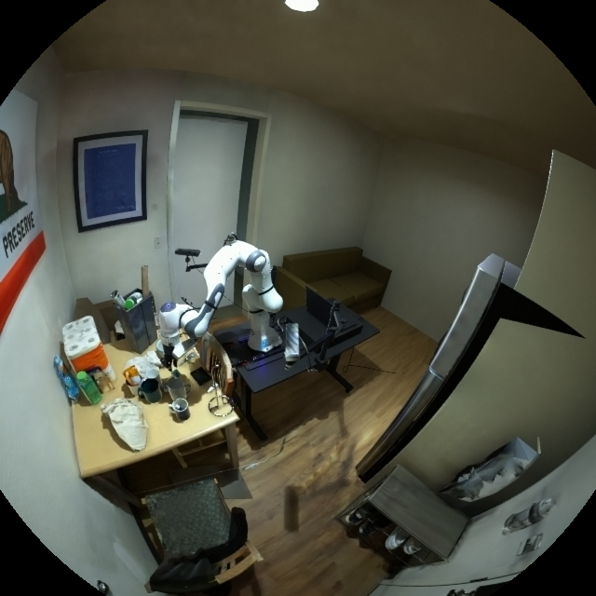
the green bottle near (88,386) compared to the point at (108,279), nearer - The green bottle near (88,386).
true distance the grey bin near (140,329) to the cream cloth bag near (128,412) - 55.4 cm.
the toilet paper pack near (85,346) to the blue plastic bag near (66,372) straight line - 24.9 cm.
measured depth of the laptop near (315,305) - 175.1 cm.
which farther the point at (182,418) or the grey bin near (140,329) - The grey bin near (140,329).
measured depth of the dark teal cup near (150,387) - 109.4 cm.
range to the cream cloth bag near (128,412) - 85.4 cm.
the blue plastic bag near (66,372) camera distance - 85.8 cm.
